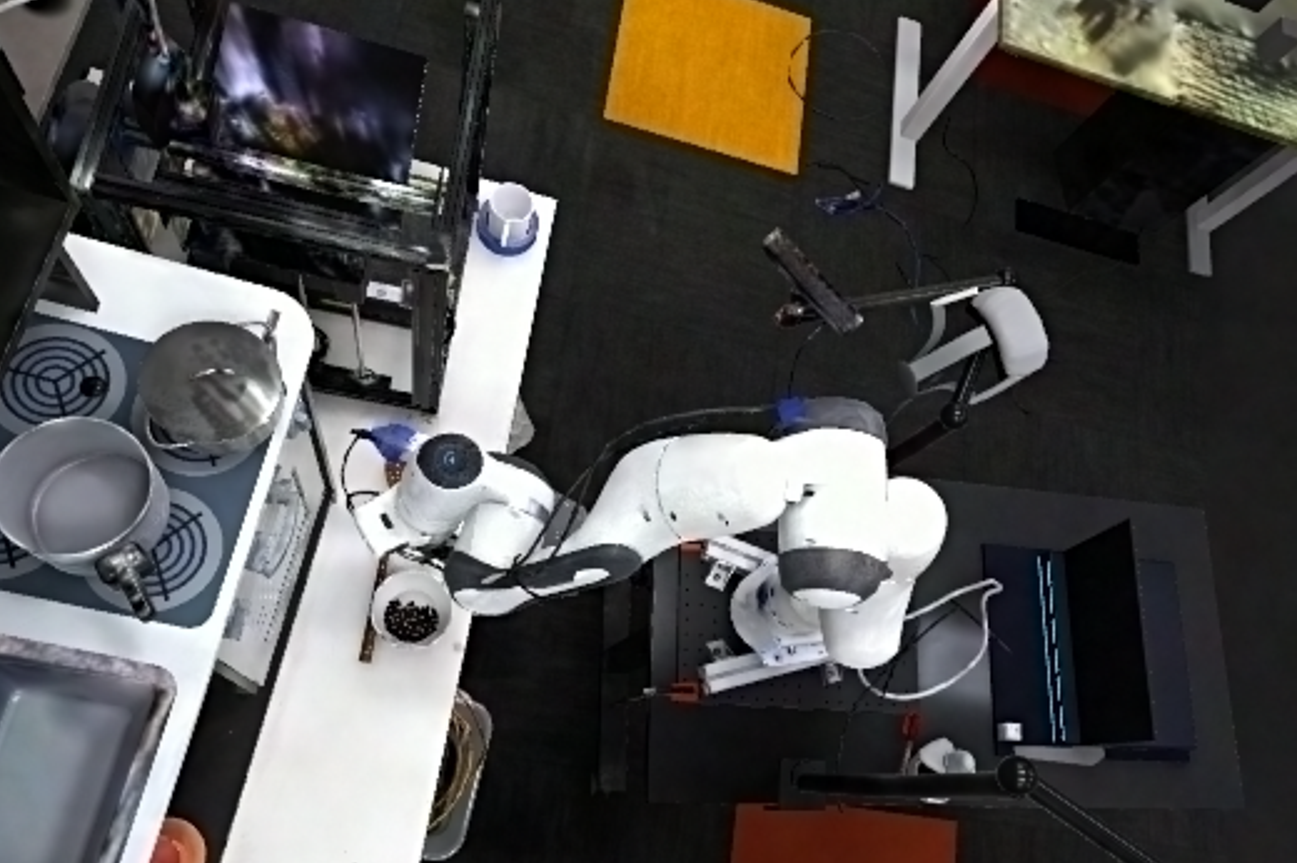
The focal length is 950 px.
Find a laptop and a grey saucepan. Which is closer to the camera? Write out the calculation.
Laptop: pixel (1136, 649), depth ≈ 153.3 cm
Grey saucepan: pixel (73, 485), depth ≈ 86.3 cm
Comparison: 86.3 < 153.3
Closer to the camera: grey saucepan
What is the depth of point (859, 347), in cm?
281.3
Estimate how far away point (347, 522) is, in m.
1.431
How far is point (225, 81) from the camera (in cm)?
111.0
